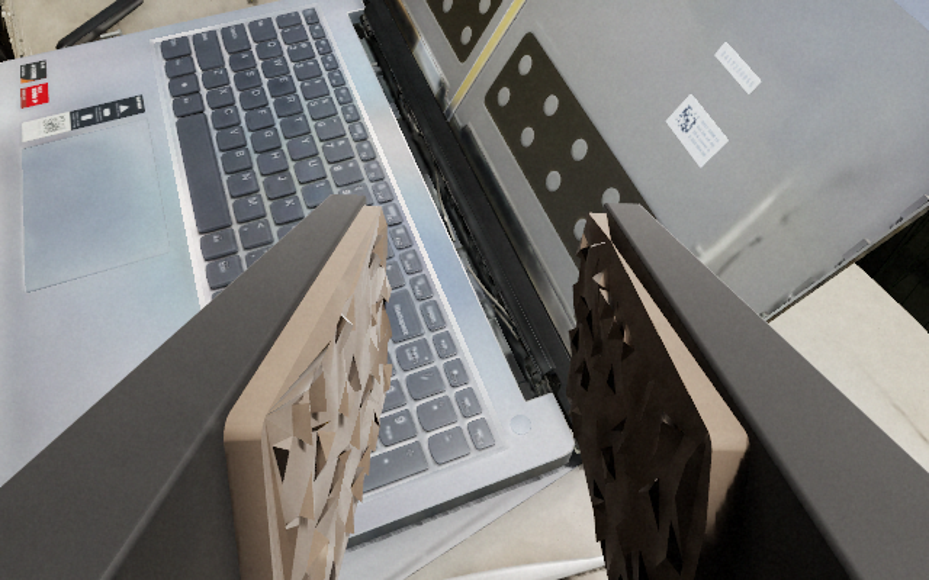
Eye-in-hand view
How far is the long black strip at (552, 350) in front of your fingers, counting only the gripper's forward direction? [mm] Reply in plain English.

196 millimeters.

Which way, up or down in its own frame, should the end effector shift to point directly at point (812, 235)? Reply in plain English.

To aim directly at point (812, 235), the end effector must shift, in its own frame, down.

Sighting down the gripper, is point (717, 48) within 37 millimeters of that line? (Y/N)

N.

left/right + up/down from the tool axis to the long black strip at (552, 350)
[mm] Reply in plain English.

The move is 32 millimeters to the right and 105 millimeters down.

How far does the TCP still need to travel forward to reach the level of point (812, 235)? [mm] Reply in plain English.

Looks like 136 millimeters.

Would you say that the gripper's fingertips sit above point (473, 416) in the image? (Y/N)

Y.

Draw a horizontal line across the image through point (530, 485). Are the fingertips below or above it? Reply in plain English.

The fingertips appear above point (530, 485) in the image.

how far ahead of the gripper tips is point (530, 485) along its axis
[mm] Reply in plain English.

About 169 millimeters, forward only.

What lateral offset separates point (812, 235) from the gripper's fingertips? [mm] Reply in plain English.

I'd say 106 millimeters to the right.

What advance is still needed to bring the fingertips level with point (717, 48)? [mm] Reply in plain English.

Point (717, 48): 189 millimeters.

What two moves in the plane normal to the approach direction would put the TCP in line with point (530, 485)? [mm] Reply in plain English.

23 millimeters to the right and 158 millimeters down.

